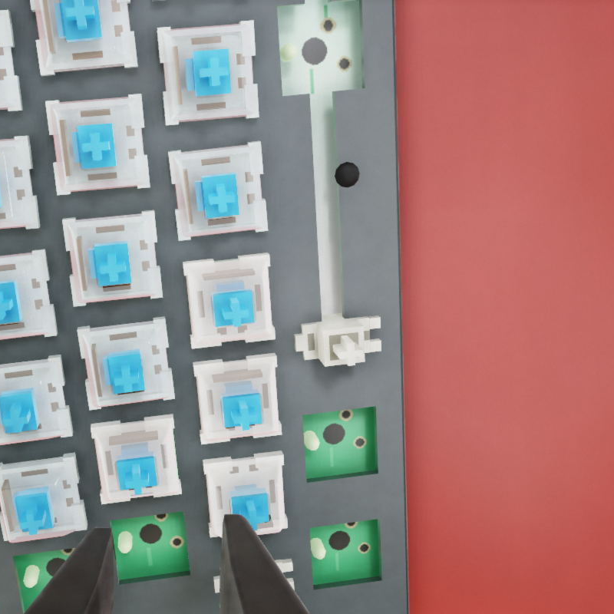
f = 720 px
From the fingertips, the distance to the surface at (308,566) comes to 4.3 cm.
